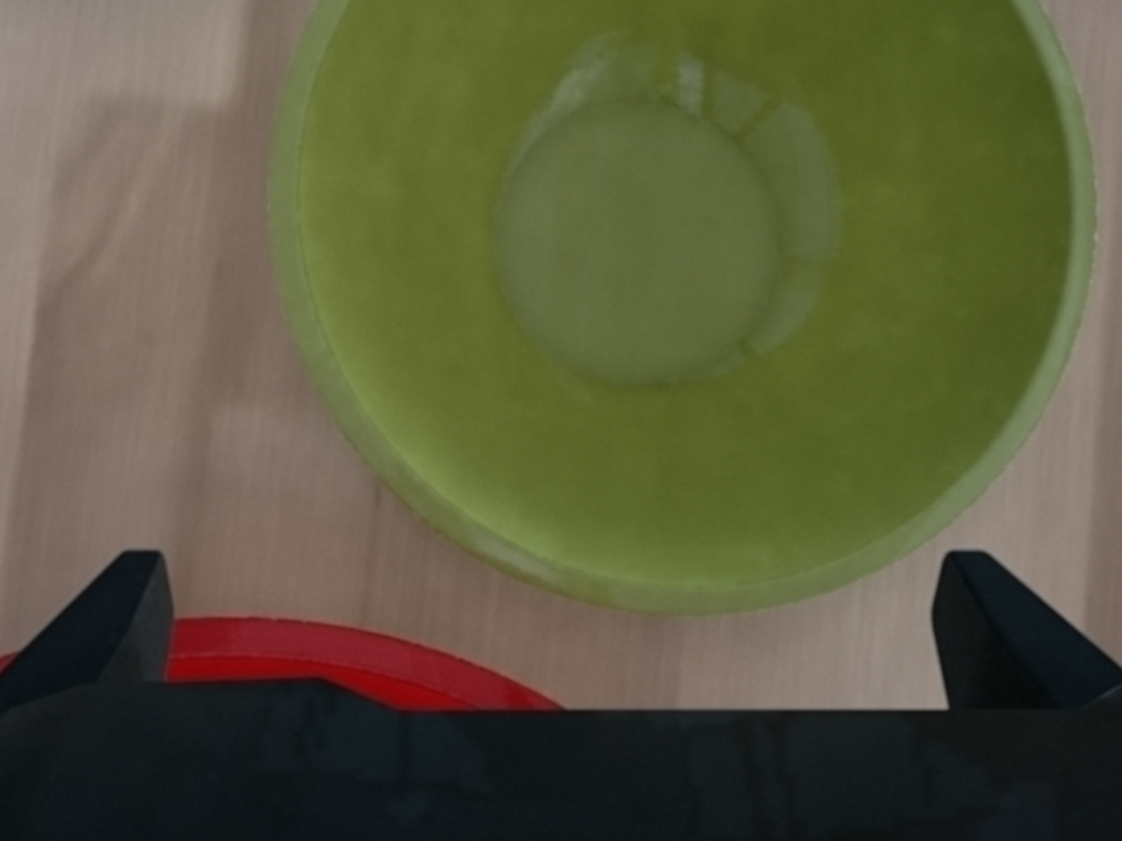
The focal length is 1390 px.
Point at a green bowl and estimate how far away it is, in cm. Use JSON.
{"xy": [635, 326], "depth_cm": 38.3}
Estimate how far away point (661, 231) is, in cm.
38.5
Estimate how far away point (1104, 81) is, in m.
0.40
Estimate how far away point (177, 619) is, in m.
0.27
